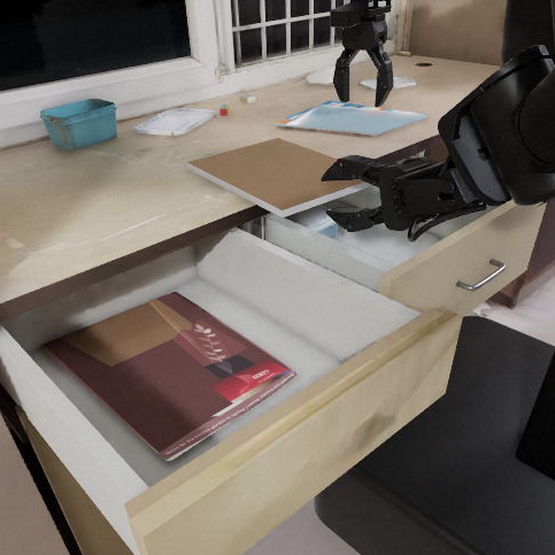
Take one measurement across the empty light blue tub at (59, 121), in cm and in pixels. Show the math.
Physical size ≈ 13.6 cm
Edge pixels: (48, 132), (115, 115)
Size in the image = √((115 − 48)² + (132 − 115)²) = 69 px
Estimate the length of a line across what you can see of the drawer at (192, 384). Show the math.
Physical size ≈ 39.3 cm
Edge pixels: (70, 473), (342, 277)
Size in the image = √((342 − 70)² + (473 − 277)²) = 335 px
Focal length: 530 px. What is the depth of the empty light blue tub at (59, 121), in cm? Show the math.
Distance from the camera = focal length × physical size / size in the image = 530 × 13.6 / 69 = 104.5 cm
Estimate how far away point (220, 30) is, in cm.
130.1
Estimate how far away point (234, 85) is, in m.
1.352
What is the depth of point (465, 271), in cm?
79.7
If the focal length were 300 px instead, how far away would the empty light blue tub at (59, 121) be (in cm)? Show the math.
Distance from the camera = focal length × physical size / size in the image = 300 × 13.6 / 69 = 59.1 cm
